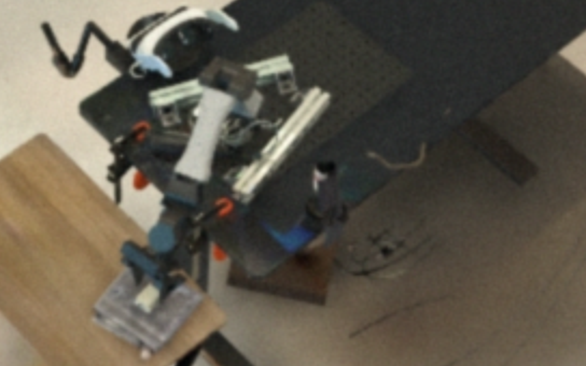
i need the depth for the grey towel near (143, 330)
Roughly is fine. Roughly 3.4 m.
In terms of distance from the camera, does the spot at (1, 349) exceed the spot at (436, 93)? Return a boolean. False
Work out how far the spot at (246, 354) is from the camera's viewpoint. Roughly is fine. Roughly 4.2 m.
